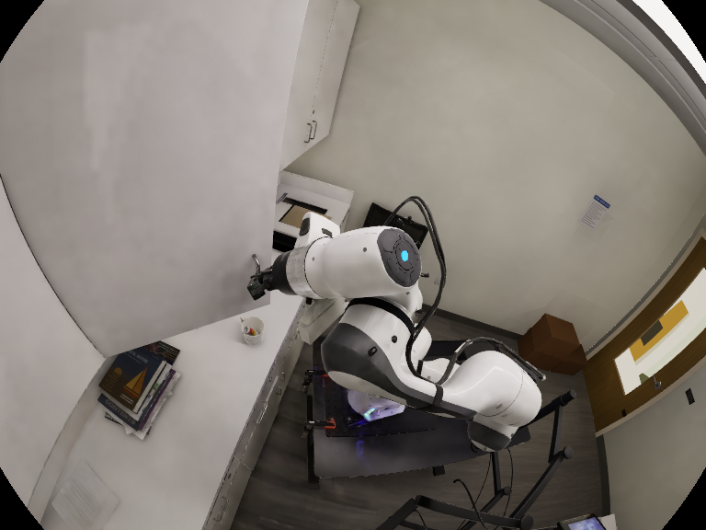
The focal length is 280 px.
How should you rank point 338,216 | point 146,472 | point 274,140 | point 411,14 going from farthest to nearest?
point 338,216 > point 411,14 > point 146,472 > point 274,140

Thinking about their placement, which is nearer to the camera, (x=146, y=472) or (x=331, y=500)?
(x=146, y=472)

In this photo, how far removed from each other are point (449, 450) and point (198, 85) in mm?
1295

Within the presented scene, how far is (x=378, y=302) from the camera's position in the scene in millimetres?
353

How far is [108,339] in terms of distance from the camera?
1.355 ft

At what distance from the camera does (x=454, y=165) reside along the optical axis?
1.718 m

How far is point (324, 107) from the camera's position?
1.432 m

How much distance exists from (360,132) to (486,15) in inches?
45.62

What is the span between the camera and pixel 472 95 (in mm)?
1396

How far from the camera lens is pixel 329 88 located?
1.381 m

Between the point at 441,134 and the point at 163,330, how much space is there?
1779 mm

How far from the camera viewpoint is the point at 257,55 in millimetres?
285

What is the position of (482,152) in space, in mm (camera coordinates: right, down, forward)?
(850, -741, 1610)

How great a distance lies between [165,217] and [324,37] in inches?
45.30

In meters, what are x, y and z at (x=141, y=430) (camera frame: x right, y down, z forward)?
(-0.739, 0.575, 0.658)

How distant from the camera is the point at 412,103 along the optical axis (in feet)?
5.015

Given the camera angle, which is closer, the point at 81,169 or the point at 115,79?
the point at 115,79
